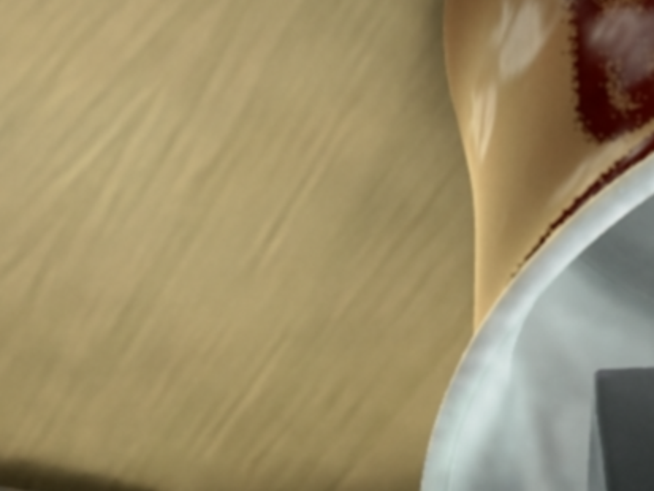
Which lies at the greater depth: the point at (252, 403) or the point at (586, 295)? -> point at (252, 403)
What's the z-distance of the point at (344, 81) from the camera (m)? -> 0.235
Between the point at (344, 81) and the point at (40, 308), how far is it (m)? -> 0.057
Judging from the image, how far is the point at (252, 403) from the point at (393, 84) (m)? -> 0.057
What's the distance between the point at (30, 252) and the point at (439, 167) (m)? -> 0.058
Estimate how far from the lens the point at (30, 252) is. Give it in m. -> 0.254
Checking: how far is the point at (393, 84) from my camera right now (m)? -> 0.235
